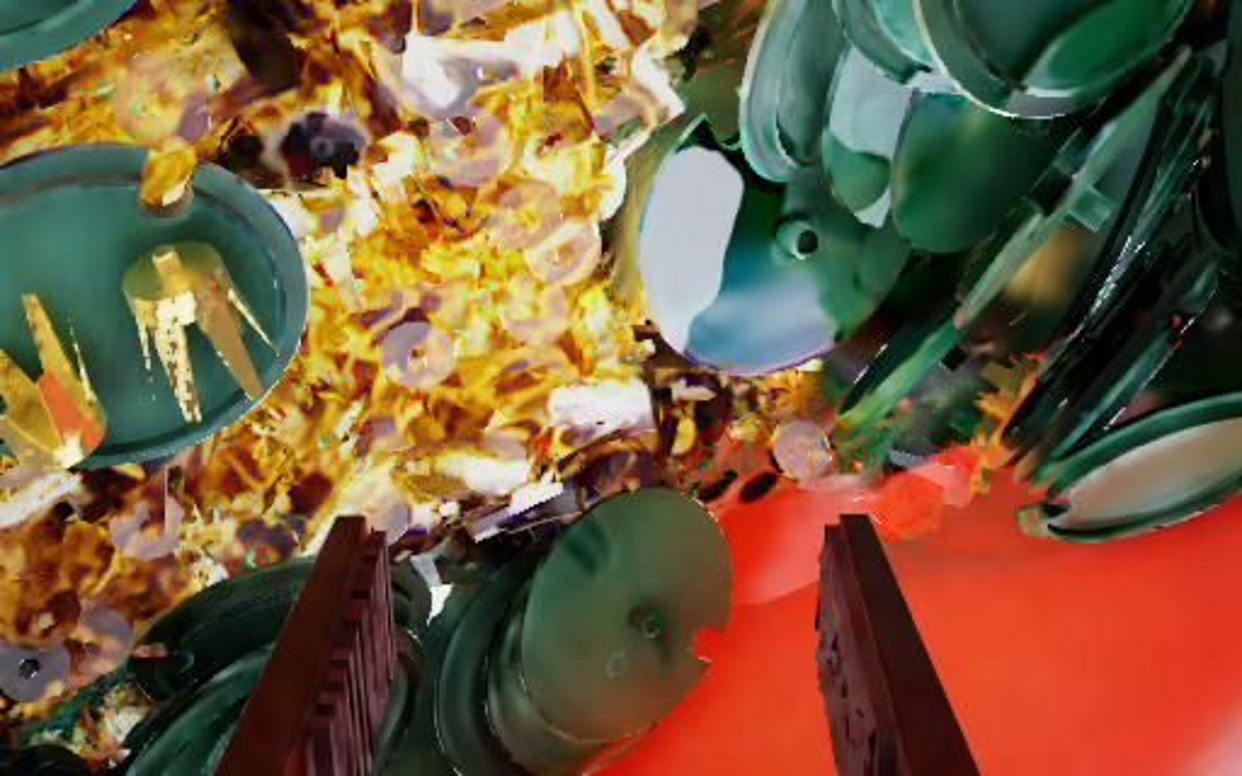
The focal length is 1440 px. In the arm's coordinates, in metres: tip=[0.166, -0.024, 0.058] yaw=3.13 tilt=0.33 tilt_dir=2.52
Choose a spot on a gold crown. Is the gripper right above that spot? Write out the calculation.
Gold crown: pixel (166, 287)
Where the gripper would land: (420, 121)
Error right in the image: about -0.054 m
Error up in the image: about -0.005 m
Image right, in the arm's axes = (cos(yaw), sin(yaw)) = (cos(3.13), sin(3.13)) = (-1.000, 0.012)
Image up, in the arm's axes = (-sin(yaw), cos(yaw)) = (-0.012, -1.000)
Move = error right * image right + error up * image up = -0.054 * (-1.000, 0.012) + (-0.005) * (-0.012, -1.000) = (0.054, 0.004) m
Target = tip + move = (0.166, -0.024) + (0.054, 0.004) = (0.220, -0.020) m
Length of the move = sqrt(0.054^2 + 0.004^2) = 0.054 m
Lined up (within 0.02 m)? 0.054 >= 0.02, so no
